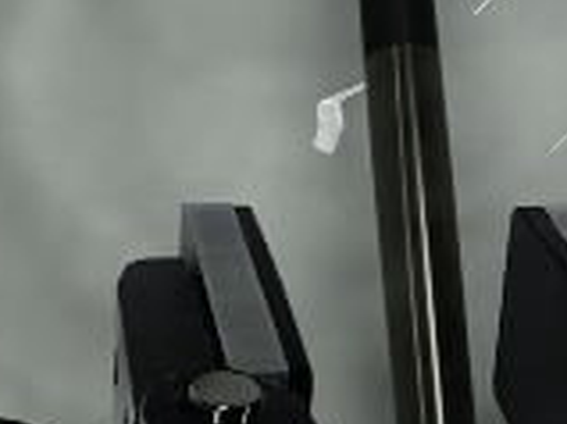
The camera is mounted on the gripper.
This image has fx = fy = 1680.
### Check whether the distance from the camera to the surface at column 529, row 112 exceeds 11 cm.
yes

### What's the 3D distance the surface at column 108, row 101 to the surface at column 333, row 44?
approx. 3.4 cm

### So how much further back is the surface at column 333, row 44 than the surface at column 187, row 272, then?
approx. 9.3 cm

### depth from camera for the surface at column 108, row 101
approx. 23.7 cm

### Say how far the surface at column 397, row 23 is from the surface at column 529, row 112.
approx. 5.1 cm

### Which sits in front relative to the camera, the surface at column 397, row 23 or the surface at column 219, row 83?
the surface at column 397, row 23

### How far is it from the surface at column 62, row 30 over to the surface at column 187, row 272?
approx. 8.9 cm

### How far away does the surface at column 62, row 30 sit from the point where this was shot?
approx. 23.6 cm

